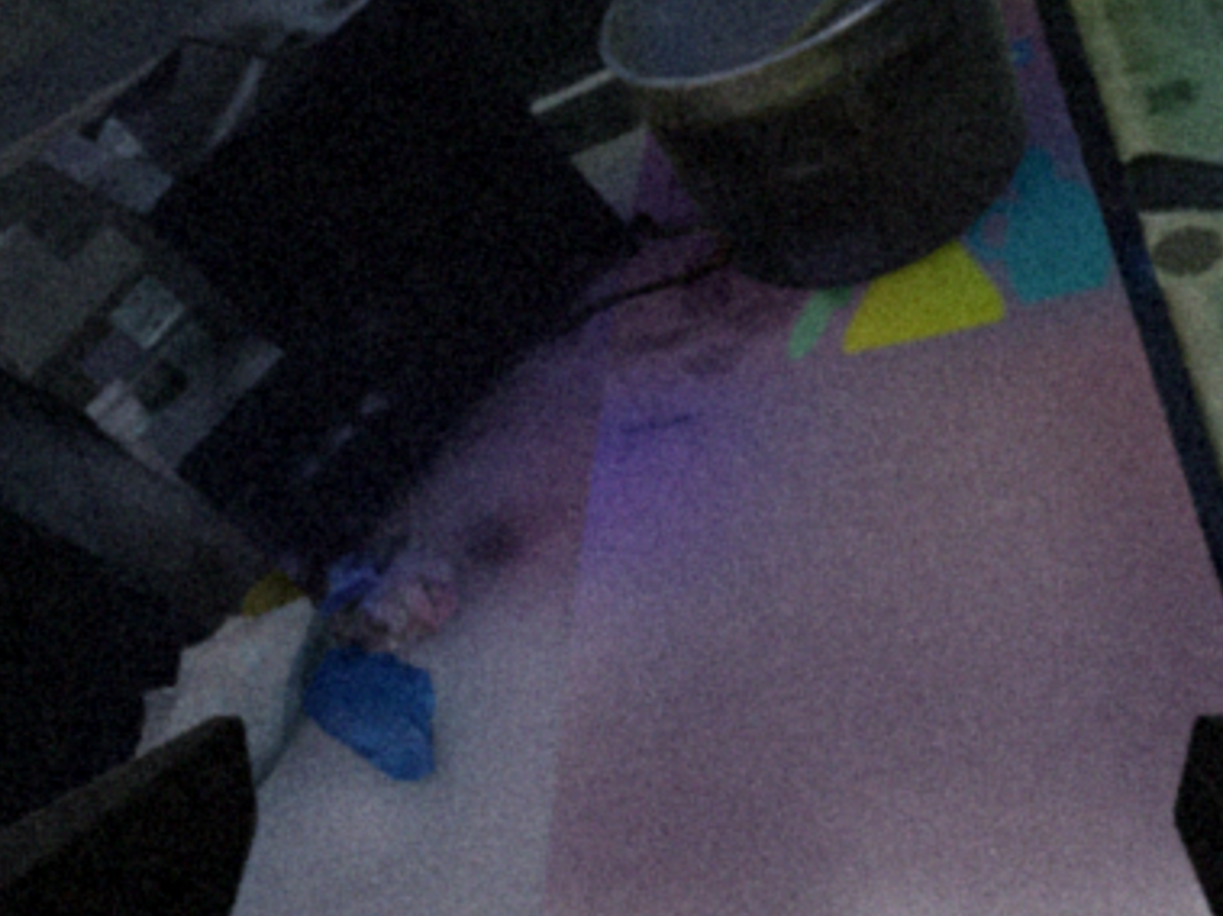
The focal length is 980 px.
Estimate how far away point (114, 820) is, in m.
0.077
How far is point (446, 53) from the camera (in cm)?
35.4
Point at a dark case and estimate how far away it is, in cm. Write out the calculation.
Location: (417, 295)
Endpoints: (113, 441), (487, 51)
Size in the image = √((487 - 113)² + (441 - 51)²) = 540 px
True size ≈ 20.4 cm
Distance = focal length × true size / size in the image = 980 × 20.4 / 540 = 37.0 cm
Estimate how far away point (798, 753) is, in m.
0.257
